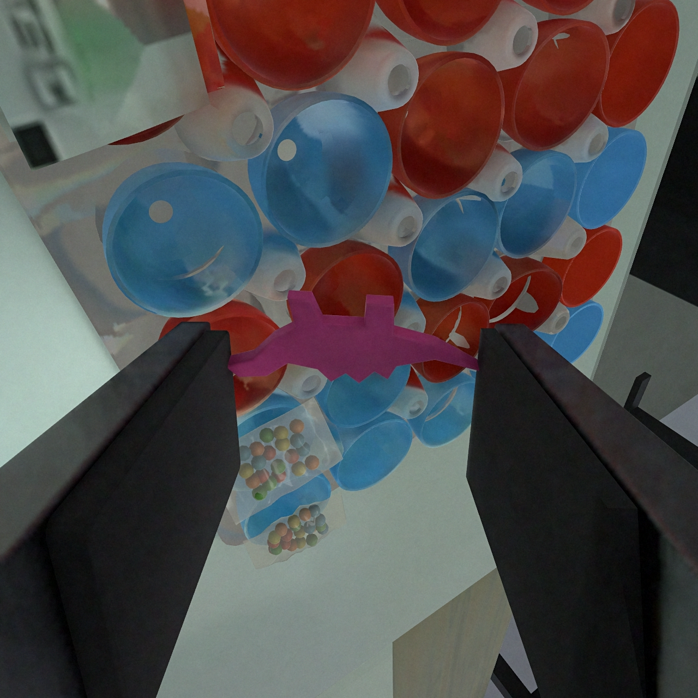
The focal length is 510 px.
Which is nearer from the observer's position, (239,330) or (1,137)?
(1,137)

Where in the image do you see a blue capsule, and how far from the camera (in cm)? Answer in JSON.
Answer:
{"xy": [199, 220], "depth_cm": 11.2}

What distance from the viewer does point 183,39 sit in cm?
7.1

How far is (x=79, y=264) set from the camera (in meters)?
0.10

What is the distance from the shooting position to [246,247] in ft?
0.35

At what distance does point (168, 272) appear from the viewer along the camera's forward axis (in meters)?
0.11

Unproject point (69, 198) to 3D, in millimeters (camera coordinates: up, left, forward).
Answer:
(27, 49, 90)

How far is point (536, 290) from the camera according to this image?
18.0 cm

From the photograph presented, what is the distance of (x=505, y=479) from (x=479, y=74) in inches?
3.77

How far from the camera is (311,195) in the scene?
121mm

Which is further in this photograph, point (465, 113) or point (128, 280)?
point (465, 113)

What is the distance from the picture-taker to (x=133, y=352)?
0.372 ft

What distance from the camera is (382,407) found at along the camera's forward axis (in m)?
0.16

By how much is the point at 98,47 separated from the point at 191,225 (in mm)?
48

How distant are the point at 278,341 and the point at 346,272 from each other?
0.252ft

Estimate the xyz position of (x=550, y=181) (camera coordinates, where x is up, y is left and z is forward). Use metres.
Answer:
(0.050, -0.060, 0.153)

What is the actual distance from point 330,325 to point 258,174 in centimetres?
4.4
